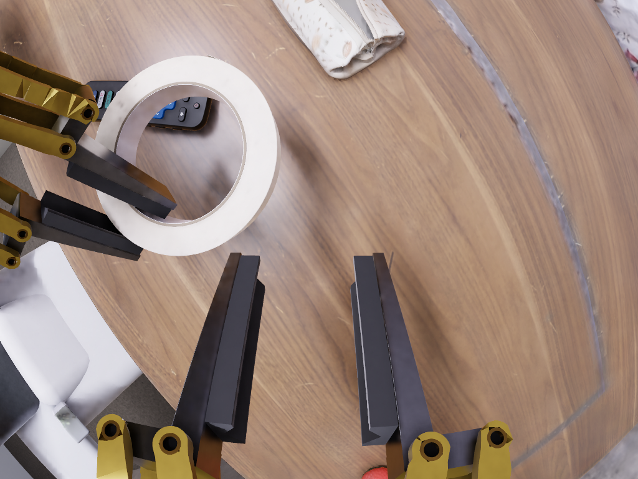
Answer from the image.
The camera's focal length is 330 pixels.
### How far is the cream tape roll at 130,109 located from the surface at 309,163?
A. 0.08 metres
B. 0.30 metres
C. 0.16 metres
C.

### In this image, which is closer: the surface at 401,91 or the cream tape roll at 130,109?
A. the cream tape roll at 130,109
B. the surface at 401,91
A.

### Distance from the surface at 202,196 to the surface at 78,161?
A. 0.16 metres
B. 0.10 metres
A.

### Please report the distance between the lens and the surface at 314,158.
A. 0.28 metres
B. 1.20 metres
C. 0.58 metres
A.

